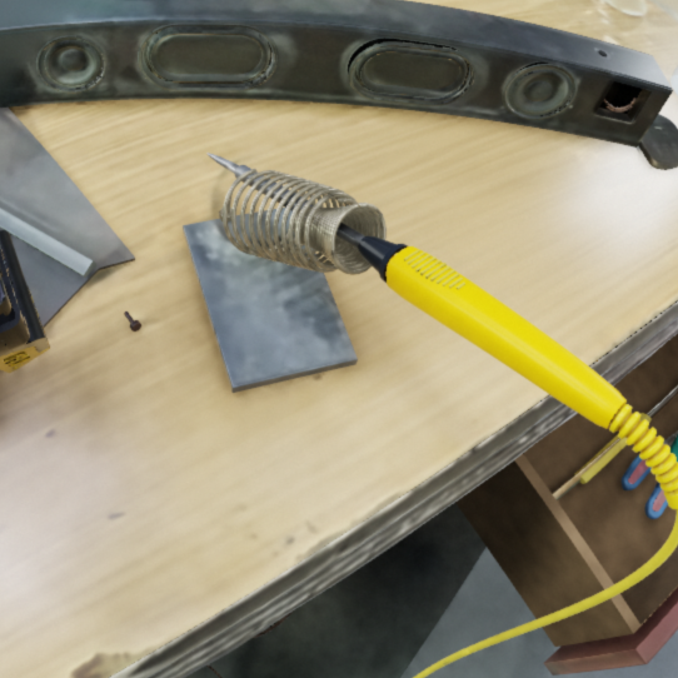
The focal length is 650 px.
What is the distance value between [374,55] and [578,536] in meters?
0.379

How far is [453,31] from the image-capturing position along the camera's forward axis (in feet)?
1.356

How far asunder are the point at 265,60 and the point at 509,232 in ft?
0.650

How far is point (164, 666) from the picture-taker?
25.6 cm

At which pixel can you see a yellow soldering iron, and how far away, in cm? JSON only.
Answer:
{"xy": [567, 373], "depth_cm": 22.0}

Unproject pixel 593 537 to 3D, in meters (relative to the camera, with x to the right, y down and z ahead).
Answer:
(0.256, 0.190, 0.588)

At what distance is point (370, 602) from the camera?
104.4 cm

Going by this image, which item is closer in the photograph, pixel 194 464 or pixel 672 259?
pixel 194 464

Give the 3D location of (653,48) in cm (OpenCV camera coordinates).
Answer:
(34.7, -33.0, 61.5)

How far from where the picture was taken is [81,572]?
0.875 feet

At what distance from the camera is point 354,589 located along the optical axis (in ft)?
3.447

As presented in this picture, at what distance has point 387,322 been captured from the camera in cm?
36.3

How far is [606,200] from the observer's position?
45.6 cm

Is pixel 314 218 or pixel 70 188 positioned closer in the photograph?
pixel 314 218

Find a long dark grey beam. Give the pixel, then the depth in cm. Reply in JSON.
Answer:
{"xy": [462, 61], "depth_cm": 42.5}

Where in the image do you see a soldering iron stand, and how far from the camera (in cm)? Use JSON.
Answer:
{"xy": [263, 295], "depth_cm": 34.9}

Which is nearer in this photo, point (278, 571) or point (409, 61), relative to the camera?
point (278, 571)

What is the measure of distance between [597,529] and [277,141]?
0.470 metres

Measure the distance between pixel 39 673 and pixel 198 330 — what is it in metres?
0.192

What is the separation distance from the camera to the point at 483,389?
353 mm
